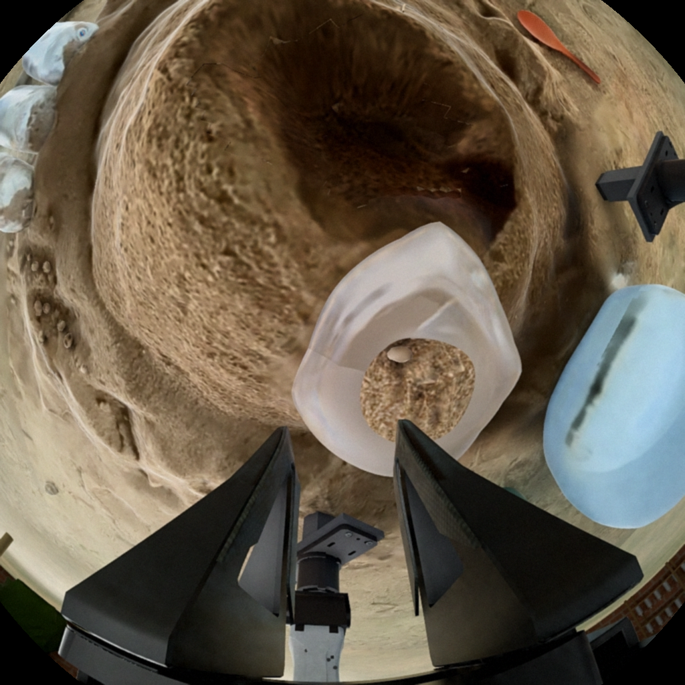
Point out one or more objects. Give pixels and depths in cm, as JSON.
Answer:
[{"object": "brown mound", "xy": [255, 220], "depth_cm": 16.1}]

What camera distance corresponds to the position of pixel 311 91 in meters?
0.20

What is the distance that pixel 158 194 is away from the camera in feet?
0.49

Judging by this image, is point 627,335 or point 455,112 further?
point 627,335

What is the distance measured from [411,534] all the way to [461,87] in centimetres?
31.0

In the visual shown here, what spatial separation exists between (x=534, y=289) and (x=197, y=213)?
39.6 cm

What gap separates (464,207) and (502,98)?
160mm

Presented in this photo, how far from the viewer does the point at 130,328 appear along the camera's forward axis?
32.1 centimetres

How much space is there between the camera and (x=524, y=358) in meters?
0.42

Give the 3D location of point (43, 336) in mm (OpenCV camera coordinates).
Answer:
(-548, -12, 343)

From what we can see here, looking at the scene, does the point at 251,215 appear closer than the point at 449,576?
No

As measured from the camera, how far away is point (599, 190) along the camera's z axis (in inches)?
13.42

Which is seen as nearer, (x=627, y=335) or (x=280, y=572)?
(x=280, y=572)

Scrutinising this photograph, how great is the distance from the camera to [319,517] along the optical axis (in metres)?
0.43

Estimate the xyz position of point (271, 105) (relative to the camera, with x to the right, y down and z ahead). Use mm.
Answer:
(-51, -173, 163)

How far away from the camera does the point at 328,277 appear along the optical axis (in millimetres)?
197

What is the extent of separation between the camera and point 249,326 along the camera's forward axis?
23.6 cm

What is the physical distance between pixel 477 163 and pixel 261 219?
0.727 ft
